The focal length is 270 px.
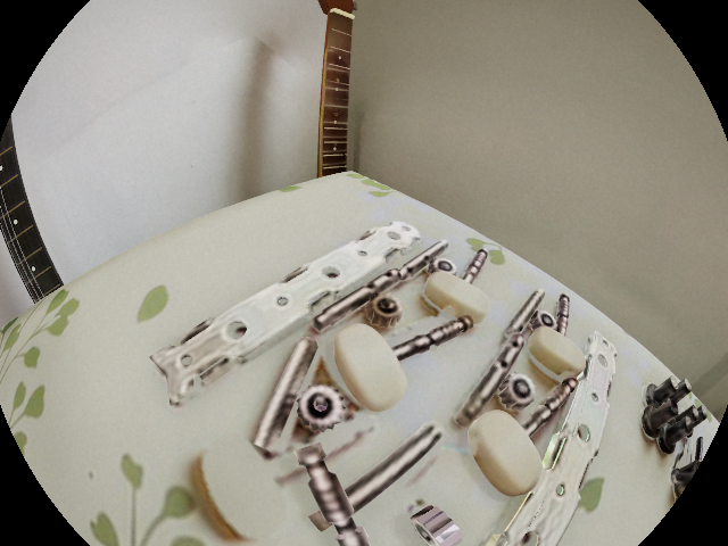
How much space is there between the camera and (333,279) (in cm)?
8.2

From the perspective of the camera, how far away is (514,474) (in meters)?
0.039

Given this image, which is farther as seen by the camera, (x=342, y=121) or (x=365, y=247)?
(x=342, y=121)

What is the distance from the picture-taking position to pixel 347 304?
0.074 meters

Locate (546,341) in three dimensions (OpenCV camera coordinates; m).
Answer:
(0.058, 0.022, 0.069)

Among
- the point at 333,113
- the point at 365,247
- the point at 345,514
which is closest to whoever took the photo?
the point at 345,514

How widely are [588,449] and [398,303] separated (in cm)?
7.4

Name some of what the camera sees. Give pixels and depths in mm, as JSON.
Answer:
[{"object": "tuner strip", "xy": [306, 281], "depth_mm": 80}, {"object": "cream tuner key", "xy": [334, 506], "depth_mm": 31}, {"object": "acoustic guitar", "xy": [340, 55], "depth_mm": 311}, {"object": "string post", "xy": [372, 478], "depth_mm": 40}]

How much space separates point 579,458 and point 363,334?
7.0cm

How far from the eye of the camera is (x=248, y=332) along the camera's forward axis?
63mm

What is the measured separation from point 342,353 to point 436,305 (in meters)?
0.038

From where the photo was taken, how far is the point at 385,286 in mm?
83

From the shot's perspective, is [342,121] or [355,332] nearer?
[355,332]

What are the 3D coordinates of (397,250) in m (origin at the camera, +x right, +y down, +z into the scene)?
(0.013, -0.008, 0.100)

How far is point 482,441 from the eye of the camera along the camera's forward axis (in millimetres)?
46

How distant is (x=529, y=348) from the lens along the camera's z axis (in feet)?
0.238

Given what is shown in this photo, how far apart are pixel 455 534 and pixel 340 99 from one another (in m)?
0.452

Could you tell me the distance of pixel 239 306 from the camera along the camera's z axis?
0.068 metres
